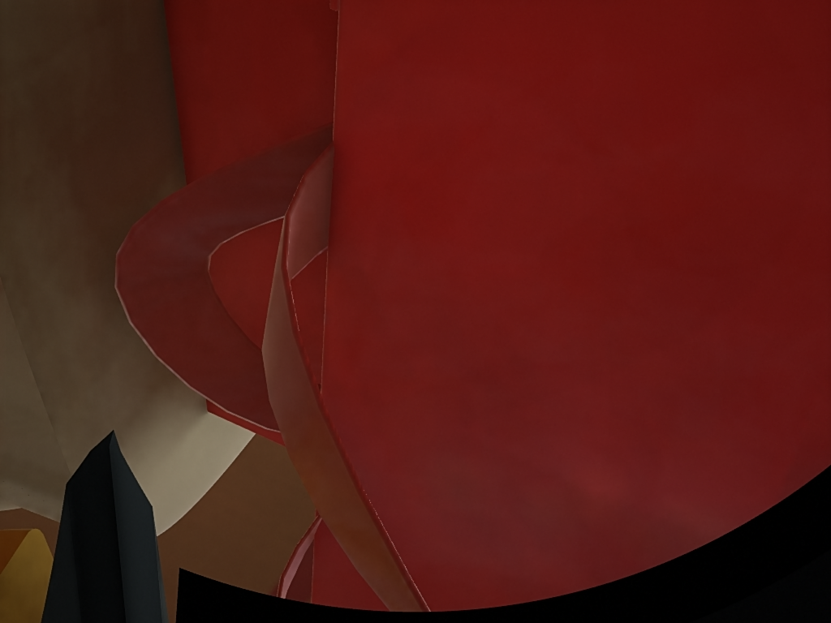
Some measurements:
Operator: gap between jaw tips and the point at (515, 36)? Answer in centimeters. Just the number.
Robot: 6.0
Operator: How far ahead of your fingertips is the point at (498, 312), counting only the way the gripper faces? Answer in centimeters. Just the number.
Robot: 0.7
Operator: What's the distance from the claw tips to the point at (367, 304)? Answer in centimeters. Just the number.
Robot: 3.1
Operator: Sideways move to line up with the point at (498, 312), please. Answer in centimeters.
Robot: right by 0.3
